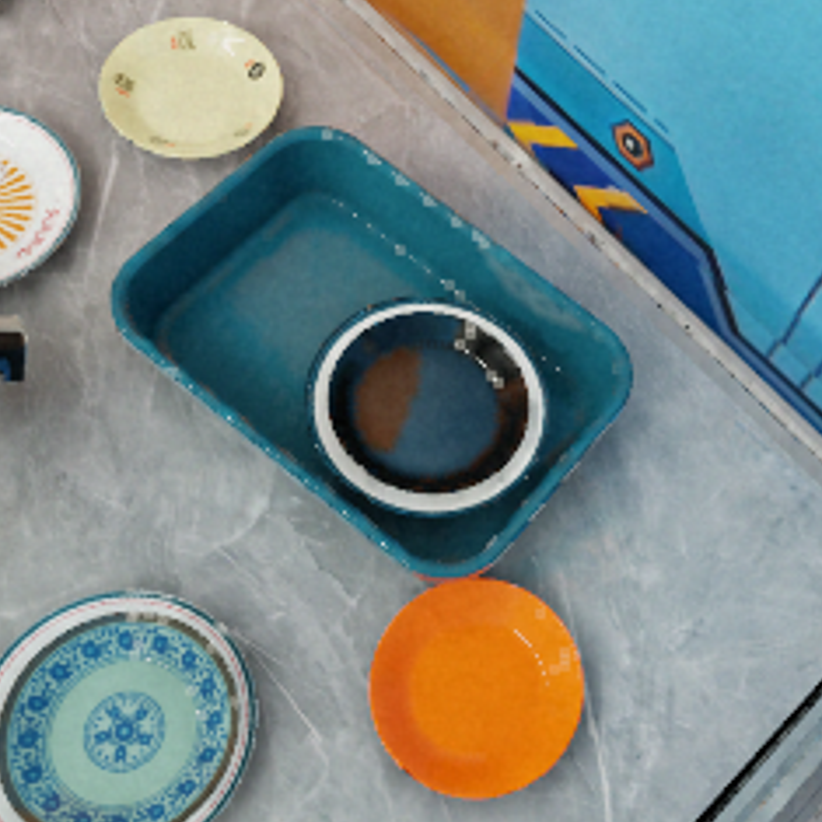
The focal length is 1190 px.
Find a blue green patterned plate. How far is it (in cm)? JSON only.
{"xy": [127, 753], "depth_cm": 76.9}
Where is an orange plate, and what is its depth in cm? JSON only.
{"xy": [463, 662], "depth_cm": 84.1}
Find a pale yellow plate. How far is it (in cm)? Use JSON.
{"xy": [155, 71], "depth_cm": 102.4}
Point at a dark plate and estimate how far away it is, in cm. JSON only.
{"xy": [404, 372], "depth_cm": 89.8}
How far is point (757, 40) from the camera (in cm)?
77.7
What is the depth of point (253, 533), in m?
0.86
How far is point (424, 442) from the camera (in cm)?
87.4
